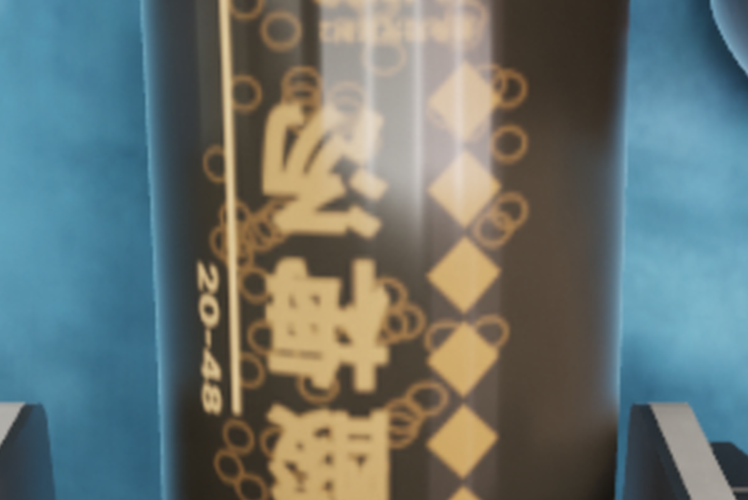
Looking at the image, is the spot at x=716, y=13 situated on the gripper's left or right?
Right
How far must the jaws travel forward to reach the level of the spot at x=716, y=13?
Approximately 19 millimeters
